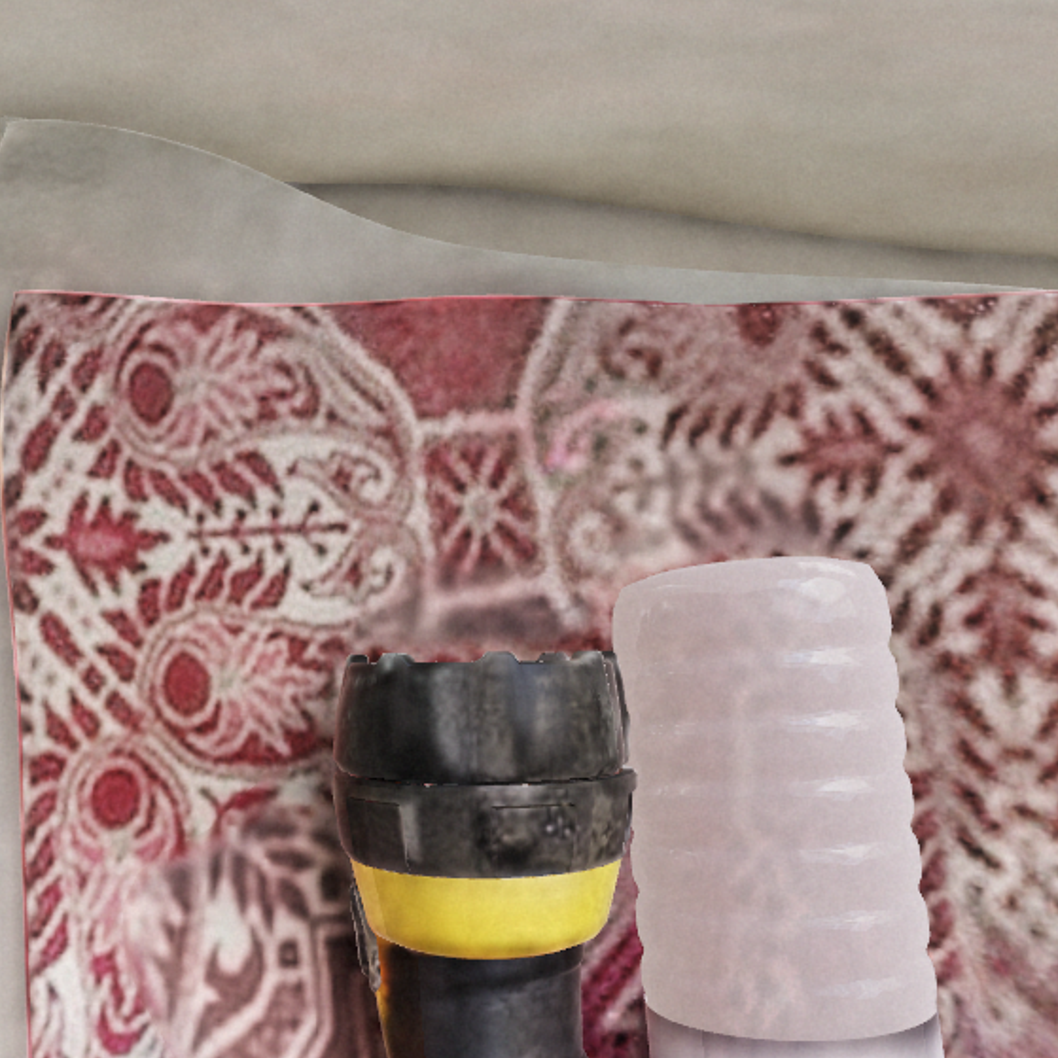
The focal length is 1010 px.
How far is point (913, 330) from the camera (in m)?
0.249
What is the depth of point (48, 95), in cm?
32.4
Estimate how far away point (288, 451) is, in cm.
25.0
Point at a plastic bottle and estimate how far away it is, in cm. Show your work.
Position in the image: (722, 867)
Edges: (647, 1030), (936, 994)
Span in the image = sqrt((936 - 647)**2 + (1030 - 994)**2) = 291 px
True span ~ 5.9 cm
Distance from the camera = focal length * true span / span in the image = 1010 * 5.9 / 291 = 20.5 cm
